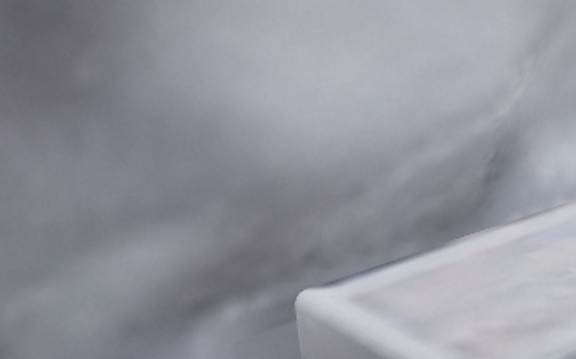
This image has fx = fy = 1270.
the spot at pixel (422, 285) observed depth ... 274 mm
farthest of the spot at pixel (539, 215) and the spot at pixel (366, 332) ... the spot at pixel (539, 215)
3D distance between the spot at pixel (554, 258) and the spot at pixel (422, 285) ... 31 mm
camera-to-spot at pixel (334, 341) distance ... 267 mm
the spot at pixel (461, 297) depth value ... 265 mm
